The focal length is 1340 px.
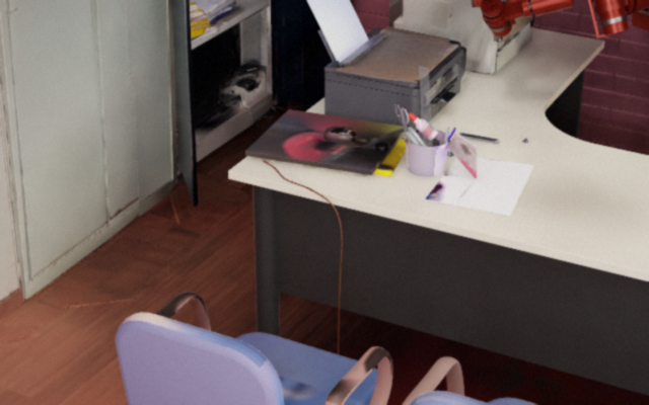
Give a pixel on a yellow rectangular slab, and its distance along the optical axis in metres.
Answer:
(381,170), 3.669 metres

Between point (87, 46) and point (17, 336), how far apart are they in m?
0.984

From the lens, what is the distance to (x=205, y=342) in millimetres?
2798

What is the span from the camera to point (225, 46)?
5605 mm

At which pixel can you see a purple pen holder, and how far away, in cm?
(422, 157), 362.3 cm

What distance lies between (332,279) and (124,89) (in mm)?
1324

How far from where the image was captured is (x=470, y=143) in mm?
3569

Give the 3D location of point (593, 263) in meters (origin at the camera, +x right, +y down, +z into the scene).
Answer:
(0.659, 0.150, 3.270)

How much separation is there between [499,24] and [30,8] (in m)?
1.439

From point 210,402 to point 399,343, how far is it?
145.0 cm

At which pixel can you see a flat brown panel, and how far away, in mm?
(395, 53), 4018 mm

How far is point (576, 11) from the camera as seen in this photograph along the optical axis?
5.031 metres

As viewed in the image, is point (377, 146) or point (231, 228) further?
point (231, 228)

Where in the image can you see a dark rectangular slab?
[299,134]

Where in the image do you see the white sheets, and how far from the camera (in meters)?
(499, 192), 3.567 meters

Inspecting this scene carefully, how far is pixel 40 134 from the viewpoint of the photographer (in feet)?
14.170

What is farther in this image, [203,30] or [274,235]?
[203,30]

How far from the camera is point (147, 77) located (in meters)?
4.816

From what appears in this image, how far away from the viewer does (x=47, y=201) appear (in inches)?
175.01

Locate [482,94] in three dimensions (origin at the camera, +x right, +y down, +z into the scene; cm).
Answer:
(49.0, -33.6, 414.9)

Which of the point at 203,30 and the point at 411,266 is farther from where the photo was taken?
the point at 203,30

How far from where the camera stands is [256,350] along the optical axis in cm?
278.1
